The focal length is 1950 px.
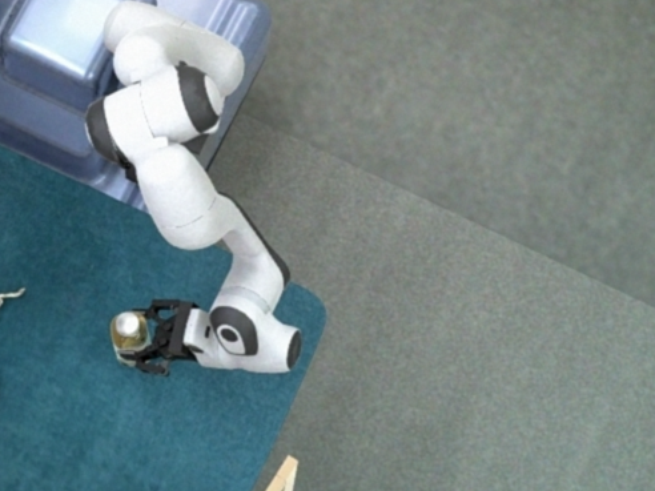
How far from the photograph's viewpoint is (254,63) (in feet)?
13.96

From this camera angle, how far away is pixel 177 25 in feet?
11.03

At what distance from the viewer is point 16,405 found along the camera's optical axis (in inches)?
140.16

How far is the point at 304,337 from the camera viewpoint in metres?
3.64

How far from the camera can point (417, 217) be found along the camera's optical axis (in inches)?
177.62

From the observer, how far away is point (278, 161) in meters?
4.52

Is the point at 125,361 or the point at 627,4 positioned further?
the point at 627,4

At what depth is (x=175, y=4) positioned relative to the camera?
13.643 ft

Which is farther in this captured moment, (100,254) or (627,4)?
(627,4)

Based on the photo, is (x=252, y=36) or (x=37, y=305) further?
(x=252, y=36)

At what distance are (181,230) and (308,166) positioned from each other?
4.759 ft

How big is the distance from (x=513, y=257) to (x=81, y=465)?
1.36 meters

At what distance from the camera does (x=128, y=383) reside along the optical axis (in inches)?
141.26

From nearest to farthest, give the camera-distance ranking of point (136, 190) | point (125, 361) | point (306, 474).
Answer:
1. point (125, 361)
2. point (136, 190)
3. point (306, 474)

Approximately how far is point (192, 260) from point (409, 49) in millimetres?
1164

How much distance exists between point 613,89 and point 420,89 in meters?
0.46

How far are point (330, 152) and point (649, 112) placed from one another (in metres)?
0.77

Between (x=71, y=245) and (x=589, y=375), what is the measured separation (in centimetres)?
138.1

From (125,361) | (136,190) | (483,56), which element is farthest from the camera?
(483,56)

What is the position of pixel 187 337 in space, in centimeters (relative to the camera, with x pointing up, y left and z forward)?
(-15.6, 23.9, 330.6)

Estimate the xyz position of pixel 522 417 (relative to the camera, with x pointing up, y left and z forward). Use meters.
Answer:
(-0.390, -0.443, 4.416)

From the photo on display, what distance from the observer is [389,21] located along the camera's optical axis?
182.13 inches

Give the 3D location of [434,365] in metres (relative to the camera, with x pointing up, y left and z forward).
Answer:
(-0.273, -0.244, 4.428)
